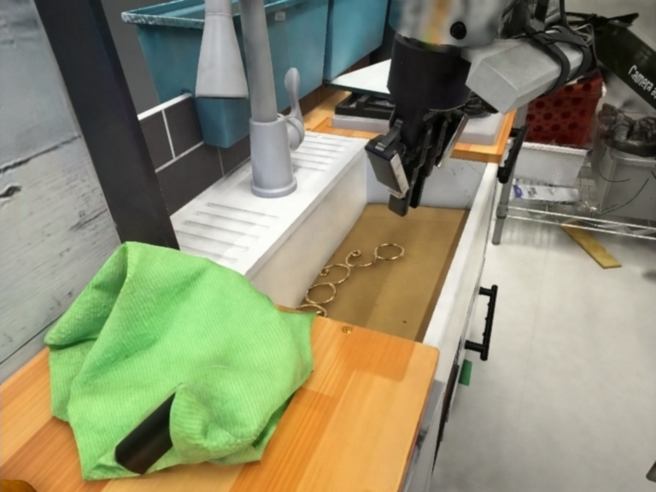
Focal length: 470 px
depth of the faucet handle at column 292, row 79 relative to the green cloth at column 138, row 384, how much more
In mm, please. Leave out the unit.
207
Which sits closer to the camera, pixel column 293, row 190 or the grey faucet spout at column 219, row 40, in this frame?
grey faucet spout at column 219, row 40
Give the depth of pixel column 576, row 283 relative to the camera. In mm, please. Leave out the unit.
1234
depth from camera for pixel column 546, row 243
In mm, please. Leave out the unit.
1393
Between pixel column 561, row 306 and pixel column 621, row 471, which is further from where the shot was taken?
pixel column 561, row 306
